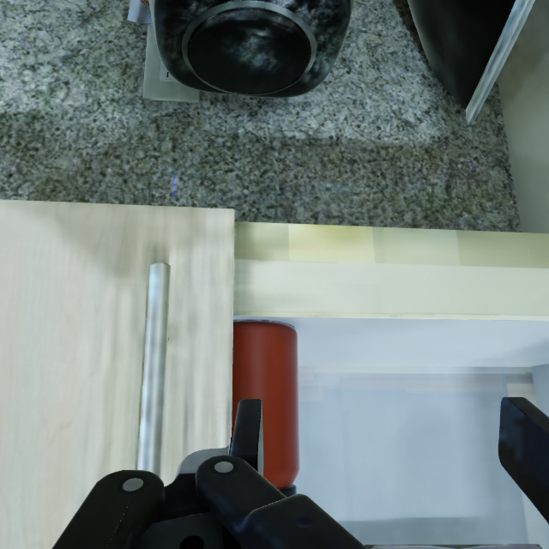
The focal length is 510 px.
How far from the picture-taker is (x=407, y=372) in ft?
2.051

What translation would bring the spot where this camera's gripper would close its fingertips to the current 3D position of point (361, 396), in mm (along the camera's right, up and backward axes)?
(71, -100, -446)

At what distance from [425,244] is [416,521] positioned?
1.204ft

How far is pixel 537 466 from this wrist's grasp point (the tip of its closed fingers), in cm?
4.8

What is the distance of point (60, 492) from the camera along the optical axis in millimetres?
280

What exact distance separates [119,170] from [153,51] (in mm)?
184

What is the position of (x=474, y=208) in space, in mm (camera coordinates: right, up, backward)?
(277, 91, -707)

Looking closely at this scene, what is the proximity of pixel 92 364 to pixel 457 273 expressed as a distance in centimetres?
25.4

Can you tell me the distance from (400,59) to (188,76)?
0.338 m

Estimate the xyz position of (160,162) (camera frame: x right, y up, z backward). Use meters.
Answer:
(-0.148, 0.146, -0.669)

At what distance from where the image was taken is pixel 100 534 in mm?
89

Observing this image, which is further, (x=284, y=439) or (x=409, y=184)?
(x=409, y=184)

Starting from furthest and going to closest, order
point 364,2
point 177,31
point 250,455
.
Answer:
point 364,2, point 177,31, point 250,455

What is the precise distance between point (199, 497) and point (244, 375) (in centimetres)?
22.8

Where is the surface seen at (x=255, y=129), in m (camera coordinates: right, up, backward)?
(-0.026, 0.199, -0.701)

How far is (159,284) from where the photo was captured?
11.34 inches

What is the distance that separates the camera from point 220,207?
66.1 cm

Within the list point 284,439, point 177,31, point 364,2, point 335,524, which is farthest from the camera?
point 364,2

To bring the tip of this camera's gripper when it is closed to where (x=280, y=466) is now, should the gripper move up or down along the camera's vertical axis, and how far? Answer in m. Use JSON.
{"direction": "down", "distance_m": 0.077}

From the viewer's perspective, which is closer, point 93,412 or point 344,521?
point 93,412

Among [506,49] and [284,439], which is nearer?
[284,439]

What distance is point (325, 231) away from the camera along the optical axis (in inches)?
14.35

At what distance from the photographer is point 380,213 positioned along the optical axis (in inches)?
27.06

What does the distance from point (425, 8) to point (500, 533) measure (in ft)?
2.138

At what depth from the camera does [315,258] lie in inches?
14.07

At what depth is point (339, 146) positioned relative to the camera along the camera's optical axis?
2.327ft

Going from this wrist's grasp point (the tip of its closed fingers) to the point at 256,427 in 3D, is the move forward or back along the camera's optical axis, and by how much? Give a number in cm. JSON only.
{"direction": "back", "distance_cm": 3.0}
